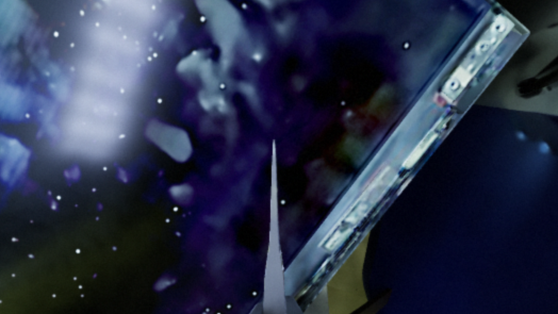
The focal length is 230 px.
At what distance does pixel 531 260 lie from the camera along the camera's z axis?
1.650 ft

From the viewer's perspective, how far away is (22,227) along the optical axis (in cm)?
9.9

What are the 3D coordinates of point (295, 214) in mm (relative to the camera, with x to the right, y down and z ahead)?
(7, 26, 99)

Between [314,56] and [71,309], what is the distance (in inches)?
6.20

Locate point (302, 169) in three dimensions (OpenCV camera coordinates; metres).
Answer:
(0.010, 0.006, 0.097)

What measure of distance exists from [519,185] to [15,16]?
2.431ft

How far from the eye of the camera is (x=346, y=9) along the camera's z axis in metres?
0.088

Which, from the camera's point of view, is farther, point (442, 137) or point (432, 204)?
point (432, 204)

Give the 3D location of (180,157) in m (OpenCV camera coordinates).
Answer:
(-0.042, 0.000, 0.096)

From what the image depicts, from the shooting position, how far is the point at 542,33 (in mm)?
822

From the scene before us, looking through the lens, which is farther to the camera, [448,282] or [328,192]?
[448,282]

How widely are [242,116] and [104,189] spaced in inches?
2.65

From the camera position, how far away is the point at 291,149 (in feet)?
0.313

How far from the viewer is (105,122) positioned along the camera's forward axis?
0.308ft

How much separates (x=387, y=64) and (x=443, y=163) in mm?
491

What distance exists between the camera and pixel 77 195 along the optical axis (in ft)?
0.320

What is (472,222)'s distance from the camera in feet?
1.610

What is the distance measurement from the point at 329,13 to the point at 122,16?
0.079 meters

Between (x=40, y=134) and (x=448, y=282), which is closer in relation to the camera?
(x=40, y=134)

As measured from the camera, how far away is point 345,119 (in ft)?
0.308

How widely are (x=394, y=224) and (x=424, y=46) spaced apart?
1.601 feet
